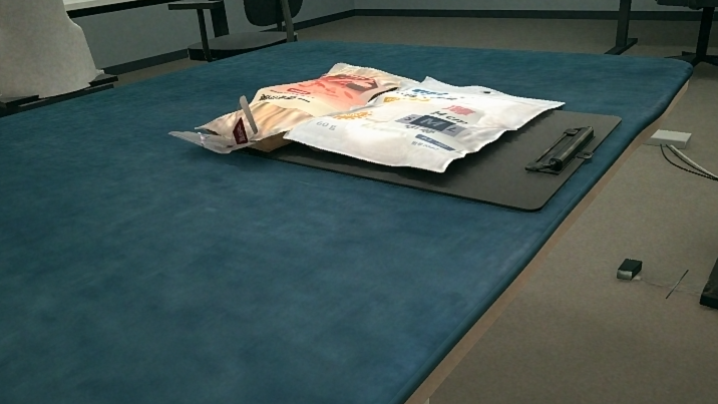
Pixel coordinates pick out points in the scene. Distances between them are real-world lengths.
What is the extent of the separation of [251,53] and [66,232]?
2.241ft

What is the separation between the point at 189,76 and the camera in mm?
892

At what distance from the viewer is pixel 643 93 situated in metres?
0.619

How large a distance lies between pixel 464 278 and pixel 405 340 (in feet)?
0.206

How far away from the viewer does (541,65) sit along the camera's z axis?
0.774 meters

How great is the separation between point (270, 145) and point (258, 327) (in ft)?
0.842

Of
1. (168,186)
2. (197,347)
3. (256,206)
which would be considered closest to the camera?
(197,347)

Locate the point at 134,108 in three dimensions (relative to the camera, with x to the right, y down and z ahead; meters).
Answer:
(-0.287, -0.119, 0.735)

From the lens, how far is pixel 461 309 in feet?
0.974

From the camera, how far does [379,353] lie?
0.271m

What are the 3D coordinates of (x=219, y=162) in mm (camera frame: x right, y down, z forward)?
(-128, -36, 526)

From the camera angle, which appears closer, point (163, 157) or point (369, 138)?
point (369, 138)

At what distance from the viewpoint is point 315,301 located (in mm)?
314

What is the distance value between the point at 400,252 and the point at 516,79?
0.440 metres

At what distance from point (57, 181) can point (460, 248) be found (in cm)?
37.2

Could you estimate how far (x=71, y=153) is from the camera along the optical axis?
585mm

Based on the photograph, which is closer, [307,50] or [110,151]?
[110,151]

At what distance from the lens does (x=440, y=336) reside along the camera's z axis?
279 mm

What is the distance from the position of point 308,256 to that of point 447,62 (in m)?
0.558

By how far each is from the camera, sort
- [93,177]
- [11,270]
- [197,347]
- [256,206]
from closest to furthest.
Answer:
[197,347] < [11,270] < [256,206] < [93,177]

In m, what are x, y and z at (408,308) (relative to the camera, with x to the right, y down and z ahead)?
(0.026, 0.056, 0.301)

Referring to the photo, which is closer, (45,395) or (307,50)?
(45,395)

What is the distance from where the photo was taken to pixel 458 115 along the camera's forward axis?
522 mm
